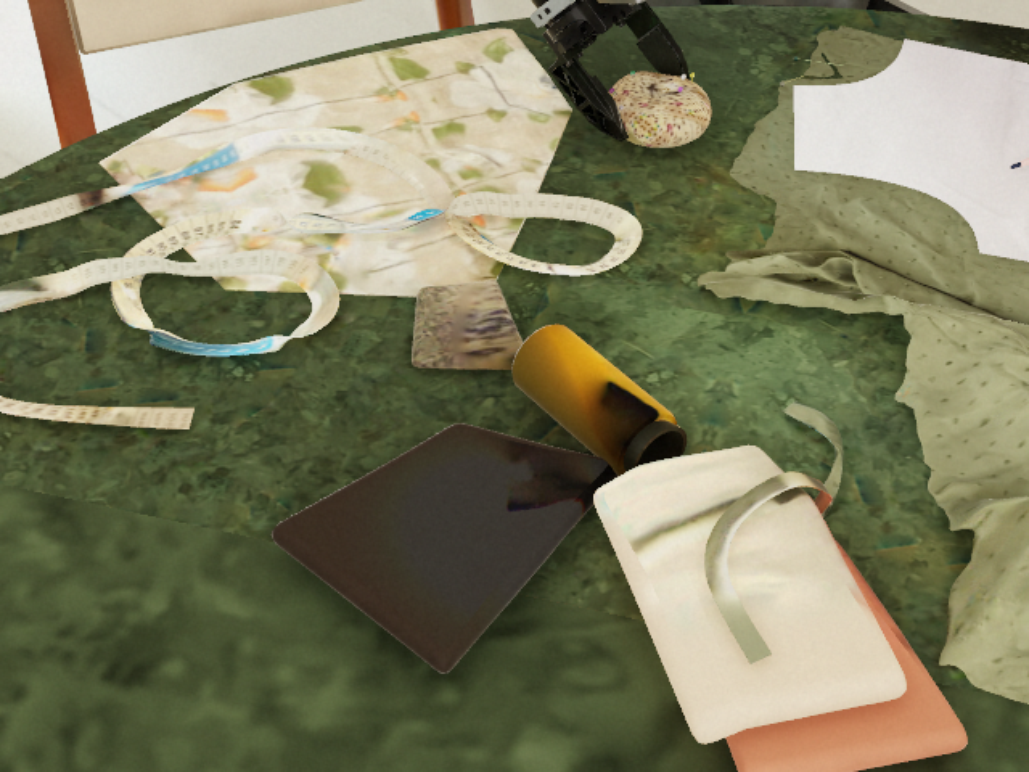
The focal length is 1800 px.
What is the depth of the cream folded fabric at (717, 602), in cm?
104.3
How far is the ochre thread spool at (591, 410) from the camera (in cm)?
111.6
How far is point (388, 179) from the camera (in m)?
1.343
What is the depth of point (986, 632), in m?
1.018
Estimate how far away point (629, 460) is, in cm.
108.3
